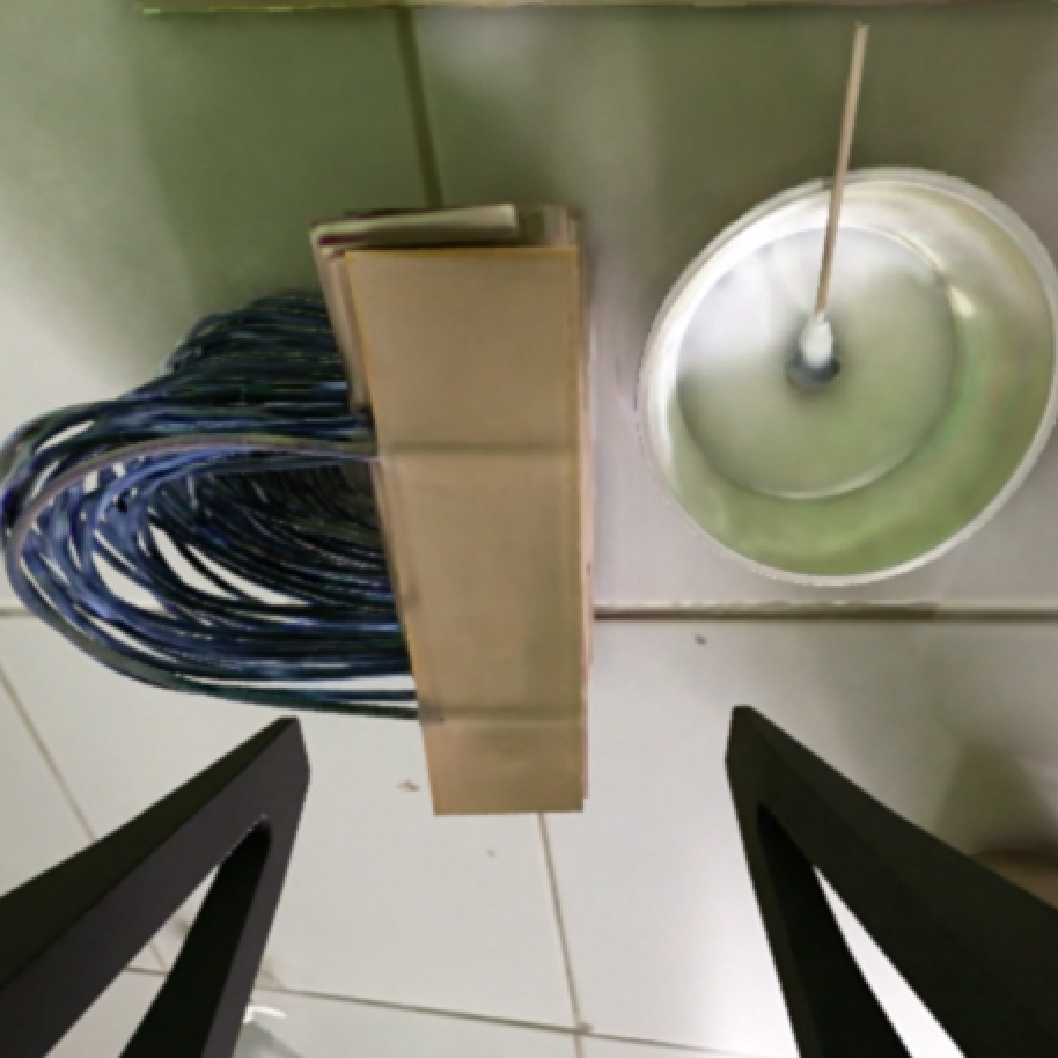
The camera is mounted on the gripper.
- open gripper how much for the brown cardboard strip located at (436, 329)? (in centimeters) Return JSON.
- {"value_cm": 4.5}
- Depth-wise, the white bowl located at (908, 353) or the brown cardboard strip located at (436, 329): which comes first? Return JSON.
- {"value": "brown cardboard strip"}
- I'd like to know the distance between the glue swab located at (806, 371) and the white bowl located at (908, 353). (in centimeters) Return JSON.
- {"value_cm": 3.3}
